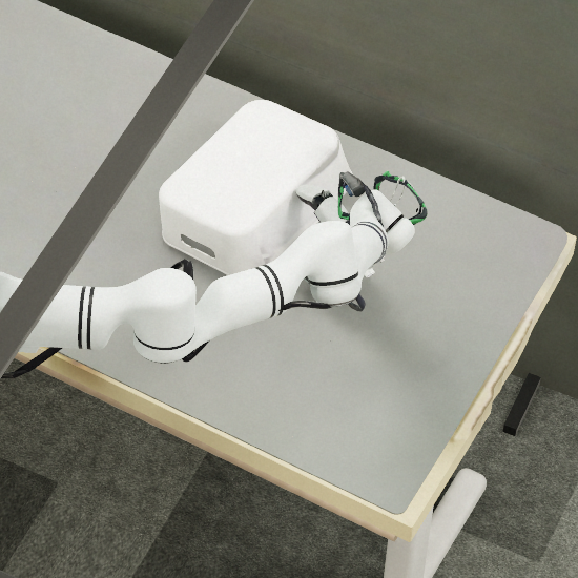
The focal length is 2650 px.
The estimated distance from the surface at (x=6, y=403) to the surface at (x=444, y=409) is 3.9 feet.
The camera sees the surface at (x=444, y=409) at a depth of 13.0 feet.
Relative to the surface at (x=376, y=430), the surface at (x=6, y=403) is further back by 3.1 feet.
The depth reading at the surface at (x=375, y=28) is 14.4 feet.
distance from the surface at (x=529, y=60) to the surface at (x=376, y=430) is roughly 2.4 feet
